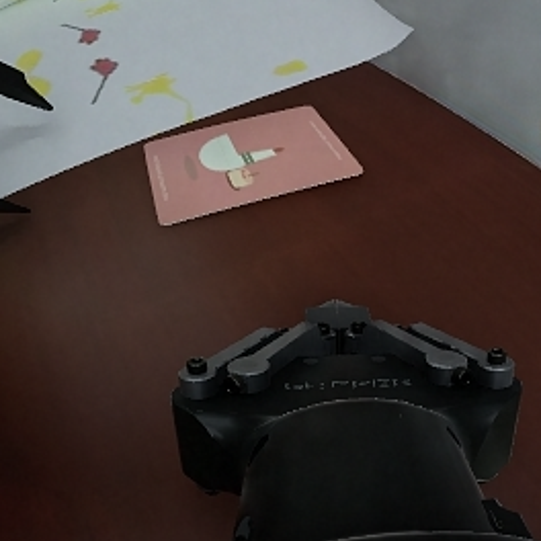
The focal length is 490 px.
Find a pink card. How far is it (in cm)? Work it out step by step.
Location: (302, 140)
Edges: (151, 185), (335, 136)
Size in the image = √((335 - 151)² + (185 - 136)²) = 190 px
Real size ≈ 13.2 cm
Distance from the camera = focal length × real size / size in the image = 490 × 13.2 / 190 = 34.0 cm
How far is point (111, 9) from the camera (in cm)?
43.4
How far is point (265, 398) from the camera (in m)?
0.116
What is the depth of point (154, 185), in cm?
30.5
